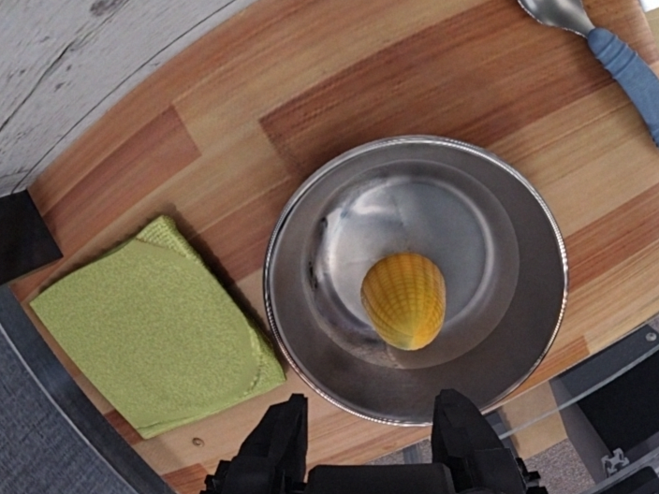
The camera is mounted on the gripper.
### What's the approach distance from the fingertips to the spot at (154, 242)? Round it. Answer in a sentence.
The spot at (154, 242) is 5 centimeters ahead.

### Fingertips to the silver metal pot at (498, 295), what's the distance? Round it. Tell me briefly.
approx 9 centimeters

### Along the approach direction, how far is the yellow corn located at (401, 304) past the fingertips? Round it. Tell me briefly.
Around 3 centimeters forward.

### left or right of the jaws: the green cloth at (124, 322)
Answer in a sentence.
Pretty sure it's left.

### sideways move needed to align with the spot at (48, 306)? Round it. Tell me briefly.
18 centimeters left or so.

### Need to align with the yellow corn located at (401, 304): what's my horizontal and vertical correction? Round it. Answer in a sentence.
Slide 1 centimeter right and 3 centimeters up.

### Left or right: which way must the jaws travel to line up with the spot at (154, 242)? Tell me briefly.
Left for the spot at (154, 242).

